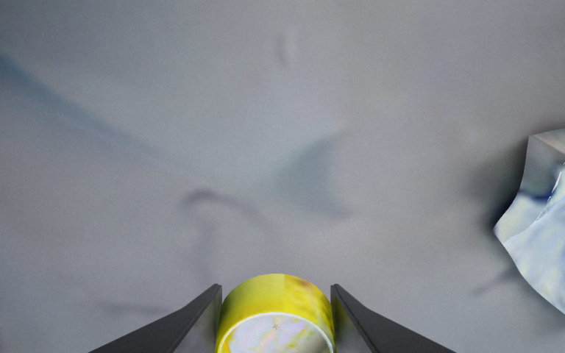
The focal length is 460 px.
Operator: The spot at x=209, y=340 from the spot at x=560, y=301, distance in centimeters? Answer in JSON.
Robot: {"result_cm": 16.8}
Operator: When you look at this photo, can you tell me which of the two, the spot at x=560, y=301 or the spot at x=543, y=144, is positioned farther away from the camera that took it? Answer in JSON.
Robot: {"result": "spot at x=560, y=301"}
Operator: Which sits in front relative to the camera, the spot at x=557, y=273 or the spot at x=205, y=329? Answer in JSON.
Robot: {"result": "spot at x=205, y=329"}
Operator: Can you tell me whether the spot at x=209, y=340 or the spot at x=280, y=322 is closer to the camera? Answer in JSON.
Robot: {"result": "spot at x=209, y=340"}
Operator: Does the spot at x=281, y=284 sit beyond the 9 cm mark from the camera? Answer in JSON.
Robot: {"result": true}
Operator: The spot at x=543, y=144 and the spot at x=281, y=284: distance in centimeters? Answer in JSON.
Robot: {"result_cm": 11.8}
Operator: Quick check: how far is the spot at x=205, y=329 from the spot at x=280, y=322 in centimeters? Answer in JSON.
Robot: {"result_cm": 3.3}
